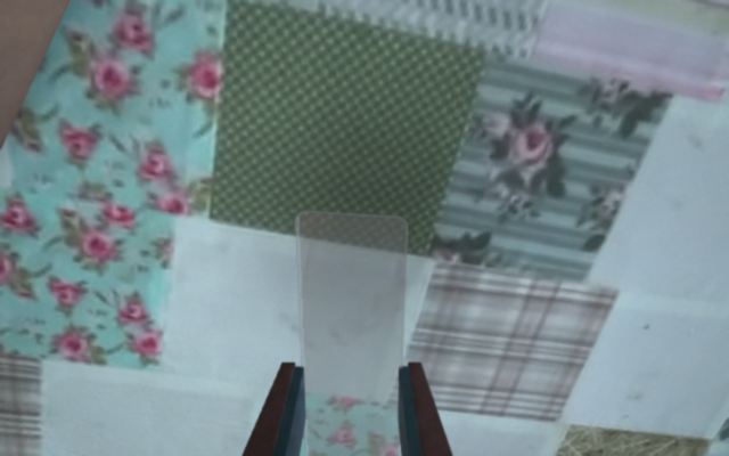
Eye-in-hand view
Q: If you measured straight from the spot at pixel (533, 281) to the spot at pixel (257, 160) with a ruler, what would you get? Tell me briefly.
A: Estimated: 5.0 inches.
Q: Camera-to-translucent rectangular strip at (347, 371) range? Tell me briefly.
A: 6.3 inches, roughly.
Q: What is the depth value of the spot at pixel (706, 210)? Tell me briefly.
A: The depth is 8.2 inches.
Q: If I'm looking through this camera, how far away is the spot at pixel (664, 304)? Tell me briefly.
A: 9.0 inches from the camera.
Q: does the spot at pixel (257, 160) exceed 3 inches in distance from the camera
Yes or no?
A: Yes
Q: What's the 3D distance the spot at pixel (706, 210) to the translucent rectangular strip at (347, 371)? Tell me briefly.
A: Close to 6.4 inches.
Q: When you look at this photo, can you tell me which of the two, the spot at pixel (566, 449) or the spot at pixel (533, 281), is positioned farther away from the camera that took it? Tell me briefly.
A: The spot at pixel (566, 449), it's more distant.
